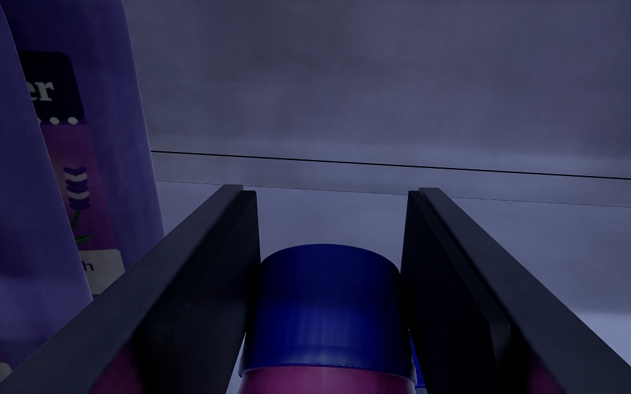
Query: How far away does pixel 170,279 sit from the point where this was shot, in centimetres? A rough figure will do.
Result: 4
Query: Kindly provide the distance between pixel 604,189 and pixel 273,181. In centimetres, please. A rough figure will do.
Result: 41
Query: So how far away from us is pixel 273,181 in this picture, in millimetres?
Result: 434
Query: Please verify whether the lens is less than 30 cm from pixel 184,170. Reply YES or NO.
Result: NO
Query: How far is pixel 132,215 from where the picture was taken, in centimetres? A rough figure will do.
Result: 20
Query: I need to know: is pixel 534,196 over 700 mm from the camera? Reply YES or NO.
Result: NO
